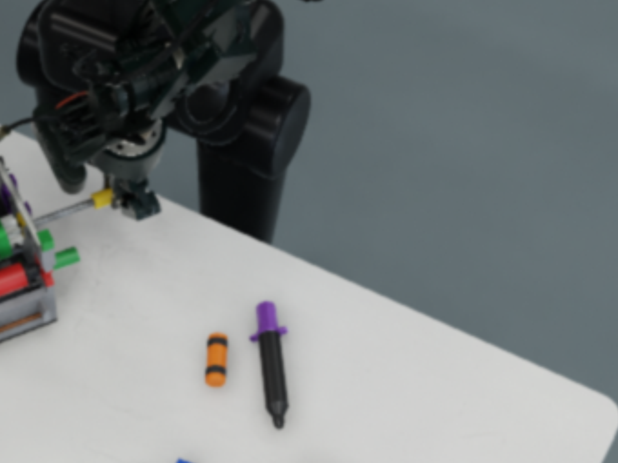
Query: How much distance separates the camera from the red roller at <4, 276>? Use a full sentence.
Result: Measured from the camera, the red roller at <4, 276> is 1.70 m away.
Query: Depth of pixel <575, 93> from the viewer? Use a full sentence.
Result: The distance between the lens and pixel <575, 93> is 3.03 m.
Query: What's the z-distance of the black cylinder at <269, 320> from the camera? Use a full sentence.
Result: As far as I can tell, the black cylinder at <269, 320> is 1.77 m from the camera.
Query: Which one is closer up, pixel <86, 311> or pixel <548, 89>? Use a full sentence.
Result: Of the two, pixel <86, 311> and pixel <548, 89>, the one nearest the camera is pixel <86, 311>.
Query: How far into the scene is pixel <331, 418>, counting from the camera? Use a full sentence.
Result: Along the camera's viewing axis, pixel <331, 418> is 1.73 m out.
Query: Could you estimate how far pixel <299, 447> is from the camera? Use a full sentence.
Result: In camera coordinates, pixel <299, 447> has a depth of 1.71 m.
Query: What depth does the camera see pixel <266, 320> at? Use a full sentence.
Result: The camera sees pixel <266, 320> at a depth of 1.77 m.
